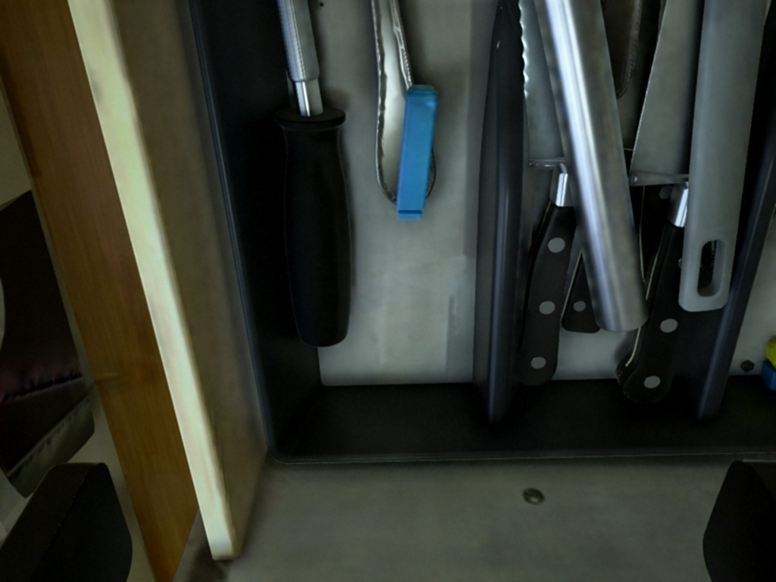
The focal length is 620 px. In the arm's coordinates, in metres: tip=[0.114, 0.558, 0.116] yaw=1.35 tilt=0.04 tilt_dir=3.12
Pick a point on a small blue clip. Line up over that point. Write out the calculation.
Small blue clip: at (411, 157)
Spot straight below the gripper: (401, 134)
Gap right in the image ≈ 0.004 m
Gap up in the image ≈ -0.006 m
Image right, in the arm's axes = (cos(yaw), sin(yaw)) = (cos(1.35), sin(1.35)) = (0.219, 0.976)
Image up, in the arm's axes = (-sin(yaw), cos(yaw)) = (-0.976, 0.219)
Move = gap right × image right + gap up × image up = 0.004 × (0.219, 0.976) + (-0.006) × (-0.976, 0.219) = (0.007, 0.003) m
New position = tip + move = (0.114, 0.558) + (0.007, 0.003) = (0.121, 0.561) m
Distance to move = √(0.007² + 0.003²) = 0.008 m
Lined up to begin with (within 0.02 m)? 0.008 < 0.02, so yes
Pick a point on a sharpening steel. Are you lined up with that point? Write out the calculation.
Sharpening steel: at (326, 247)
Spot straight below the gripper: (401, 134)
Gap right in the image ≈ -0.032 m
Gap up in the image ≈ -0.044 m
Image right, in the arm's axes = (cos(yaw), sin(yaw)) = (cos(1.35), sin(1.35)) = (0.219, 0.976)
Image up, in the arm's axes = (-sin(yaw), cos(yaw)) = (-0.976, 0.219)
Move = gap right × image right + gap up × image up = -0.032 × (0.219, 0.976) + (-0.044) × (-0.976, 0.219) = (0.036, -0.041) m
New position = tip + move = (0.114, 0.558) + (0.036, -0.041) = (0.150, 0.517) m
Distance to move = √(0.036² + (-0.041)²) = 0.055 m
Lined up (within 0.02 m)? 0.055 ≥ 0.02, so no
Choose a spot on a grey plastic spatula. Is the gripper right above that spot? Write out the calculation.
Grey plastic spatula: at (739, 32)
Spot straight below the gripper: (401, 134)
Gap right in the image ≈ 0.118 m
Gap up in the image ≈ 0.043 m
Image right, in the arm's axes = (cos(yaw), sin(yaw)) = (cos(1.35), sin(1.35)) = (0.219, 0.976)
Image up, in the arm's axes = (-sin(yaw), cos(yaw)) = (-0.976, 0.219)
Move = gap right × image right + gap up × image up = 0.118 × (0.219, 0.976) + 0.043 × (-0.976, 0.219) = (-0.016, 0.125) m
New position = tip + move = (0.114, 0.558) + (-0.016, 0.125) = (0.098, 0.683) m
Distance to move = √((-0.016)² + 0.125²) = 0.126 m
Lined up (within 0.02 m)? 0.126 ≥ 0.02, so no
